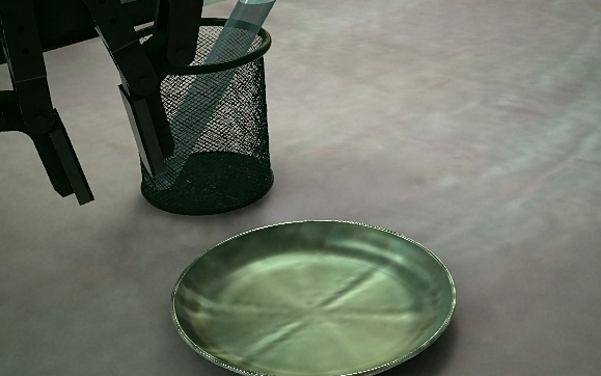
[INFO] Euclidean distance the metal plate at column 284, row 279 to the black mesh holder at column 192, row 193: 9.4 centimetres
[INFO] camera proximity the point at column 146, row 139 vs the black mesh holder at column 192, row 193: the point at column 146, row 139
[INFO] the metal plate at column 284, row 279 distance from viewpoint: 51.7 centimetres
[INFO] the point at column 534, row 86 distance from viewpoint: 74.3 centimetres
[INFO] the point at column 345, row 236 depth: 53.9 centimetres
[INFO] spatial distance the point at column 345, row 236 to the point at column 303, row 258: 2.6 centimetres
